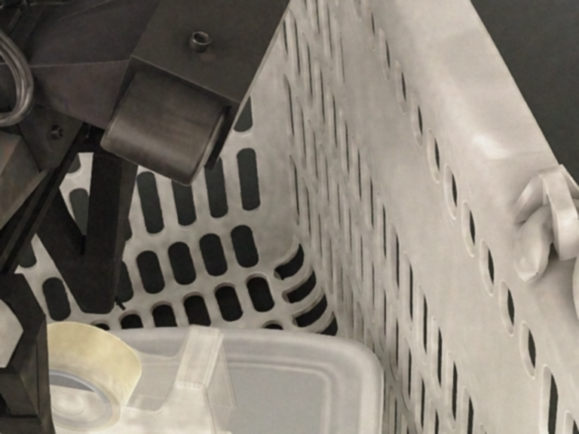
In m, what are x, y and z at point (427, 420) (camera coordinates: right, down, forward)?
(0.048, 0.071, 0.665)

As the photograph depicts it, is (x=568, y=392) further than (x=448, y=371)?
No

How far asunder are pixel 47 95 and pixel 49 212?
0.399ft

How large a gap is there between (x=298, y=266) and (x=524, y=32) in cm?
18.1

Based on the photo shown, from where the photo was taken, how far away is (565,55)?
91.7 cm

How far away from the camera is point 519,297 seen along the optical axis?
50.6 cm

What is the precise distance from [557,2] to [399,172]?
348 millimetres

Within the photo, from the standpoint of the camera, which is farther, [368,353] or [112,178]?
[368,353]

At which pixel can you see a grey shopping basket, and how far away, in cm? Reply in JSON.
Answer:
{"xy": [531, 209], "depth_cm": 50.2}

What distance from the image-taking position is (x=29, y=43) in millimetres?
553

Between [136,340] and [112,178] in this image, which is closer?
[112,178]

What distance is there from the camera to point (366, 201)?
0.69m

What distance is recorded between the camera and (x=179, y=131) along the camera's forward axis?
0.50 m

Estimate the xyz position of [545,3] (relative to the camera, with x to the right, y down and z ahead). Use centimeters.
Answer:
(12.7, -10.6, 94.6)

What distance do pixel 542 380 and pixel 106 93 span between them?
5.58 inches

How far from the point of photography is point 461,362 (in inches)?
23.55

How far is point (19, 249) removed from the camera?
593 millimetres

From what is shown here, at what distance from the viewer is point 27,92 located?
0.54 meters
